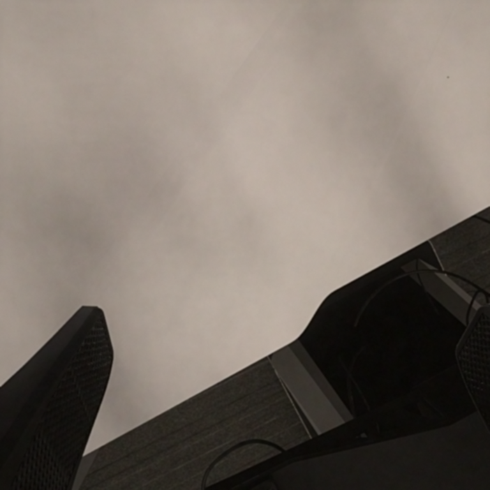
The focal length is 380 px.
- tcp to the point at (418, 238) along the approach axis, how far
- 23.6cm
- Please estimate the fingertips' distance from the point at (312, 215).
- 26.9cm
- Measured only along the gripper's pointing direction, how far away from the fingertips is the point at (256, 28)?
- 32.7cm
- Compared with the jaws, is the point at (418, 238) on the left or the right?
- Right
